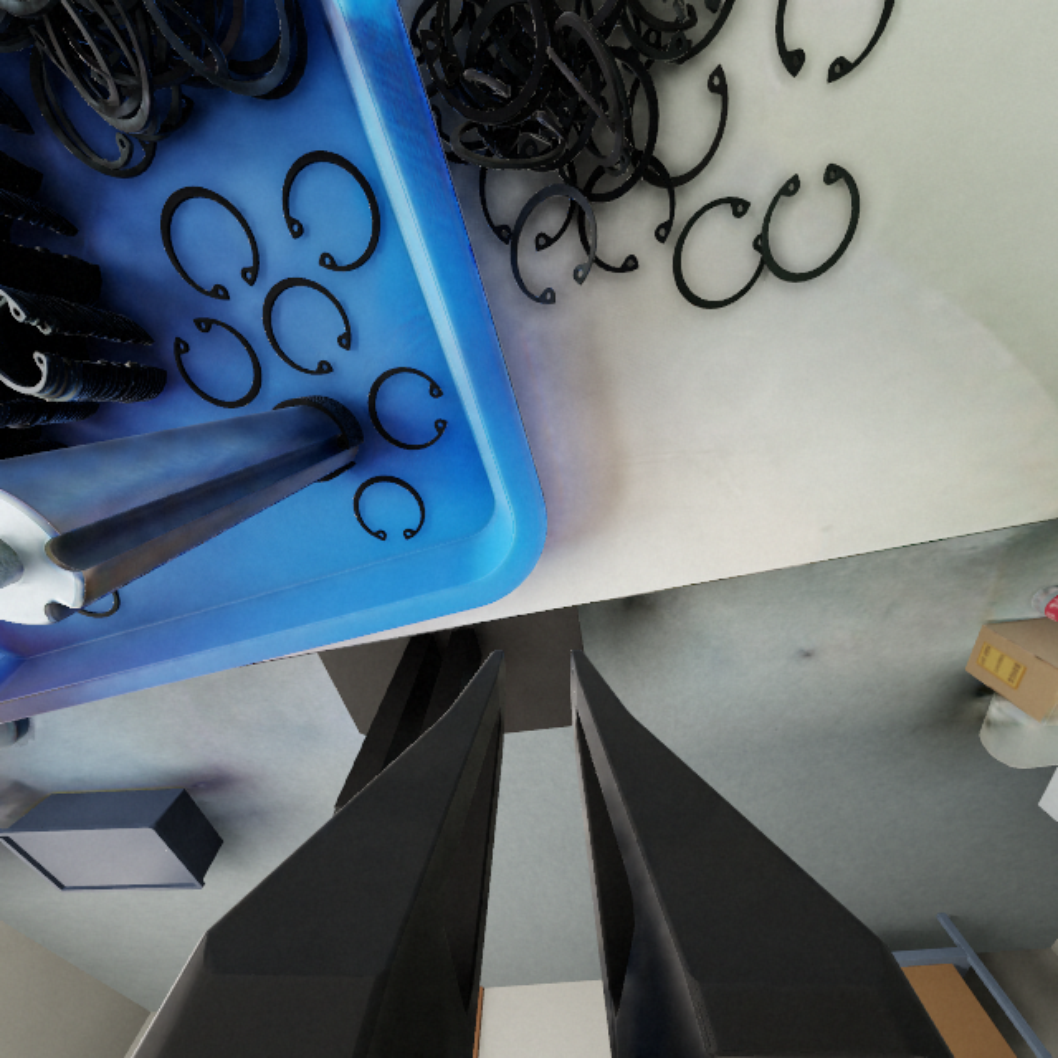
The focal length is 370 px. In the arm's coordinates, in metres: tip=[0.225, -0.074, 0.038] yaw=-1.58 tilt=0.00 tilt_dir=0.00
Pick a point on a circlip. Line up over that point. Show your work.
Circlip: at (795, 181)
Where the gripper would land: (537, 558)
Error right in the picture ≈ 0.096 m
Error up in the picture ≈ 0.139 m
Picture right, in the arm's axes = (cos(yaw), sin(yaw)) = (cos(-1.58), sin(-1.58)) = (-0.009, -1.000)
Picture up, in the arm's axes = (-sin(yaw), cos(yaw)) = (1.000, -0.009)
Move = error right * picture right + error up * picture up = 0.096 * (-0.009, -1.000) + 0.139 * (1.000, -0.009) = (0.138, -0.097) m
Goal = tip + move = (0.225, -0.074) + (0.138, -0.097) = (0.363, -0.171) m
Distance to move = sqrt(0.138^2 + (-0.097)^2) = 0.169 m
Lined up to begin with (within 0.02 m)? 0.169 >= 0.02, so no
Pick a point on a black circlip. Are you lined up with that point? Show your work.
Black circlip: at (372, 417)
Where the gripper would land: (537, 558)
Error right in the picture ≈ -0.076 m
Error up in the picture ≈ 0.058 m
Picture right, in the arm's axes = (cos(yaw), sin(yaw)) = (cos(-1.58), sin(-1.58)) = (-0.009, -1.000)
Picture up, in the arm's axes = (-sin(yaw), cos(yaw)) = (1.000, -0.009)
Move = error right * picture right + error up * picture up = -0.076 * (-0.009, -1.000) + 0.058 * (1.000, -0.009) = (0.059, 0.075) m
Goal = tip + move = (0.225, -0.074) + (0.059, 0.075) = (0.284, 0.001) m
Distance to move = sqrt(0.059^2 + 0.075^2) = 0.095 m
Lined up (within 0.02 m)? 0.095 >= 0.02, so no
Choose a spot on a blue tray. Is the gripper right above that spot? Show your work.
Blue tray: at (225, 144)
Where the gripper would land: (537, 558)
Error right in the picture ≈ -0.111 m
Error up in the picture ≈ 0.155 m
Picture right, in the arm's axes = (cos(yaw), sin(yaw)) = (cos(-1.58), sin(-1.58)) = (-0.009, -1.000)
Picture up, in the arm's axes = (-sin(yaw), cos(yaw)) = (1.000, -0.009)
Move = error right * picture right + error up * picture up = -0.111 * (-0.009, -1.000) + 0.155 * (1.000, -0.009) = (0.156, 0.110) m
Goal = tip + move = (0.225, -0.074) + (0.156, 0.110) = (0.381, 0.036) m
Distance to move = sqrt(0.156^2 + 0.110^2) = 0.191 m
Lined up (within 0.02 m)? 0.191 >= 0.02, so no
